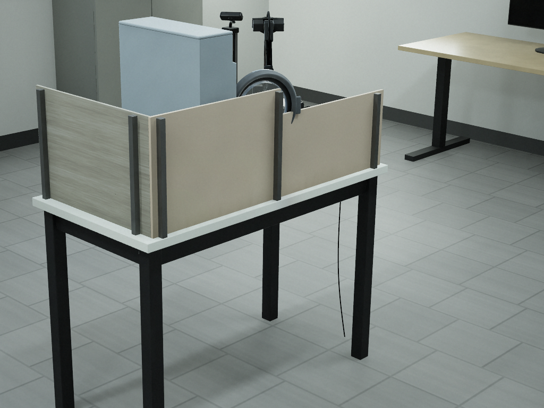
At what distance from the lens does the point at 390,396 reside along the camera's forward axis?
3.74 metres

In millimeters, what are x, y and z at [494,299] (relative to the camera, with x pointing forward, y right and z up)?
(4566, 984, -422)

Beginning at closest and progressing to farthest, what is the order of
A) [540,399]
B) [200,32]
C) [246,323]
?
[200,32] → [540,399] → [246,323]

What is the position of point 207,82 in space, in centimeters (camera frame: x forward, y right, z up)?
(309.7, -19.4, 36.6)

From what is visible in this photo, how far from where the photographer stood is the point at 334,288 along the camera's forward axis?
4645 mm

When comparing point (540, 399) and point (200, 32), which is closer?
point (200, 32)

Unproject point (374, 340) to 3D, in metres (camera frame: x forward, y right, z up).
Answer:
(4.166, 0.415, -0.550)

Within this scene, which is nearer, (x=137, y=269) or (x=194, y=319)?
(x=194, y=319)

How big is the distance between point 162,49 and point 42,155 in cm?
53.1

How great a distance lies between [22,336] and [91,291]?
48.7 centimetres

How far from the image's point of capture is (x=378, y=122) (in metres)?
3.68

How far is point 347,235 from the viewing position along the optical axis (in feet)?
17.33

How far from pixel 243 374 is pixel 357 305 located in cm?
50.8

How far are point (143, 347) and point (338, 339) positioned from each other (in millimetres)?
1205

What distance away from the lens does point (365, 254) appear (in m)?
3.86

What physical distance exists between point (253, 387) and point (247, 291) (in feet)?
2.83

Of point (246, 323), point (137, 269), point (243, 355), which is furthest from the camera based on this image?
point (137, 269)

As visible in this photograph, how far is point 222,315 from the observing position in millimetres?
4358

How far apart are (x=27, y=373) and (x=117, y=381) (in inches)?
13.75

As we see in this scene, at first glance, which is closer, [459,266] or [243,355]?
[243,355]

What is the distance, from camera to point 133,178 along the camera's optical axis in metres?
3.00

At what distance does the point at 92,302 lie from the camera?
14.653 ft

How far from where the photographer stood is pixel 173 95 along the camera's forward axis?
3.17 metres
